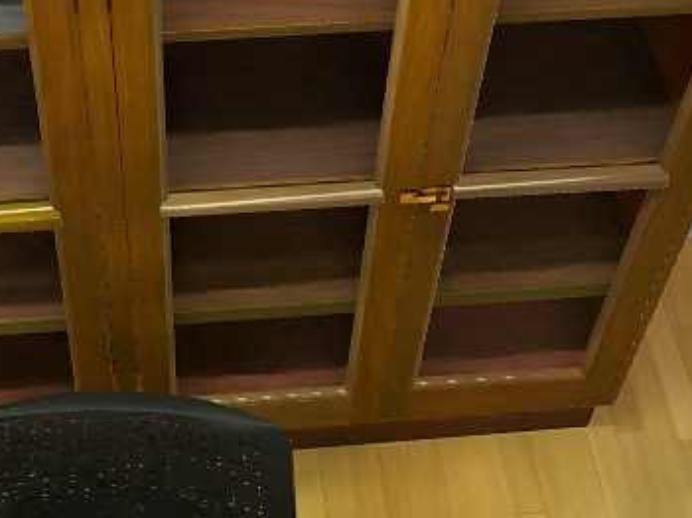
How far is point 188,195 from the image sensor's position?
202.8 cm

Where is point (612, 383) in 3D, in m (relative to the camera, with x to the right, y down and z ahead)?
(0.482, 0.226, 2.583)

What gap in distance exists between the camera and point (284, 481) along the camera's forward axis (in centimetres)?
177.4

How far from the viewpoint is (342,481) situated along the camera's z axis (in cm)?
263.6

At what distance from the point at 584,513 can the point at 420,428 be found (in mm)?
339

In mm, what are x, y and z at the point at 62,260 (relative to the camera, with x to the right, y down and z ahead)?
(-427, 2, 2091)

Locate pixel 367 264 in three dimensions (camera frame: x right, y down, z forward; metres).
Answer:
(0.034, 0.010, 2.208)

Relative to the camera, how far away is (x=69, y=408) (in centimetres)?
174.1

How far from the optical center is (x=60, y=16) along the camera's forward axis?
1.72m

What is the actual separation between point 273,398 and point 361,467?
0.28 meters

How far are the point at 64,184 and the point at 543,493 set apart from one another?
1169mm

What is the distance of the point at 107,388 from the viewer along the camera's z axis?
7.783 feet

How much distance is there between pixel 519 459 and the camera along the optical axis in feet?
8.83

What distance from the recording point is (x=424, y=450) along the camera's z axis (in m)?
2.69

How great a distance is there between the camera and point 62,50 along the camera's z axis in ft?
5.78
